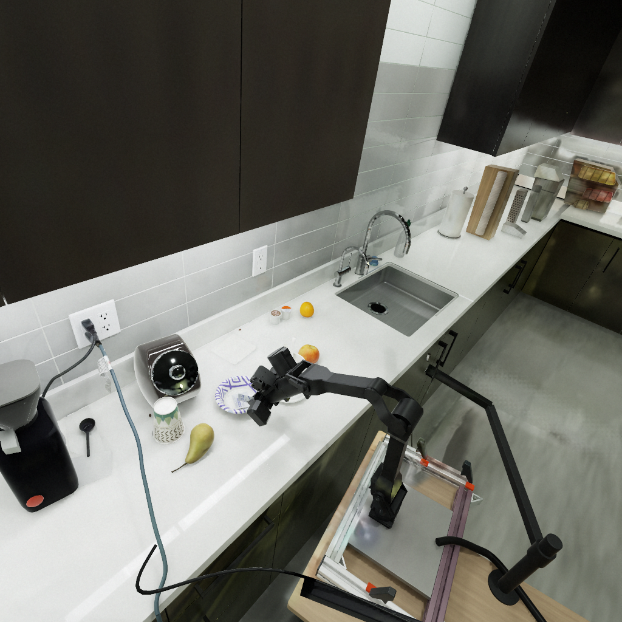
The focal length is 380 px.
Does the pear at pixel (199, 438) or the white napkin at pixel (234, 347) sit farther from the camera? white napkin
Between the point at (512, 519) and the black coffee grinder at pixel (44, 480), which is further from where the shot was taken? point at (512, 519)
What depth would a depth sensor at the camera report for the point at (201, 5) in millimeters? 554
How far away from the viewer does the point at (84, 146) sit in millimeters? 525
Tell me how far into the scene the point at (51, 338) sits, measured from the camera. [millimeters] 959
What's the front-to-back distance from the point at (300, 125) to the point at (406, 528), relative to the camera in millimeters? 185
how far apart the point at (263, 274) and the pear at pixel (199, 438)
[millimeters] 691
